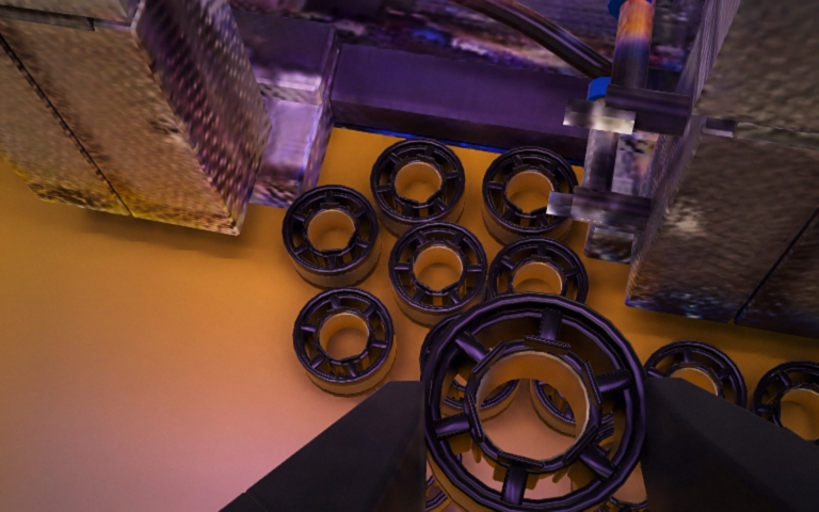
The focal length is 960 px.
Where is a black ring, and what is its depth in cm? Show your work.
Location: (442, 162)
Opposite edges: (372, 196), (464, 173)
Apparent size = sqrt((464 - 372)^2 + (196 - 173)^2) = 95 px
Actual size ≈ 2.6 cm
Distance from the camera = focal length * actual size / apparent size = 960 * 2.6 / 95 = 26.3 cm
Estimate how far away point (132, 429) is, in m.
0.25
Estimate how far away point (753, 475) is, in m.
0.08
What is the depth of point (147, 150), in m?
0.21
